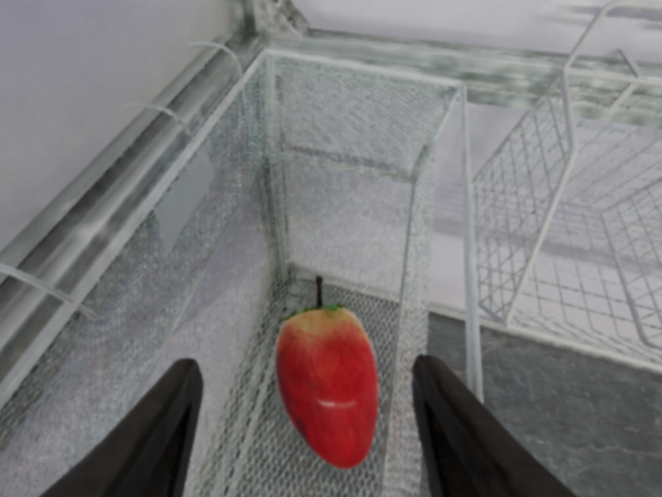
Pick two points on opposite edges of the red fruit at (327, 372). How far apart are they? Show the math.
Actual span ≈ 5.2 cm
Edges: (276, 383), (376, 363)
Span in the image = sqrt((376 - 276)^2 + (383 - 363)^2) = 102 px
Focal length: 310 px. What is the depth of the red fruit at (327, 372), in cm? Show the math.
Depth = focal length * actual span / span in the image = 310 * 5.2 / 102 = 15.8 cm
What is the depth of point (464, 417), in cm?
6.7
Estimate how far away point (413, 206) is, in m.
0.259
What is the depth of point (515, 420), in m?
0.405
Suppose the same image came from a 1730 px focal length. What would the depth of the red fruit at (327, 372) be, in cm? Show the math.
Depth = focal length * actual span / span in the image = 1730 * 5.2 / 102 = 88.2 cm
